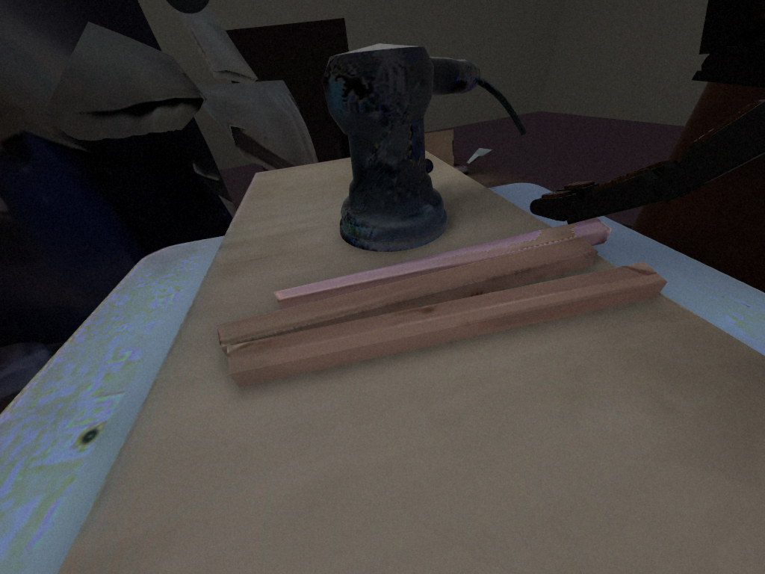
### Quick check: how far is the power sander located at [385, 215] from the wooden strip located at [301, 349]?
14.4 centimetres

### Verify: width of the wooden strip located at [301, 349] > 5 centimetres? (yes/no)
no

### Of the two, the wooden strip located at [301, 349] and the power sander located at [385, 215], which one is farther back?
the power sander

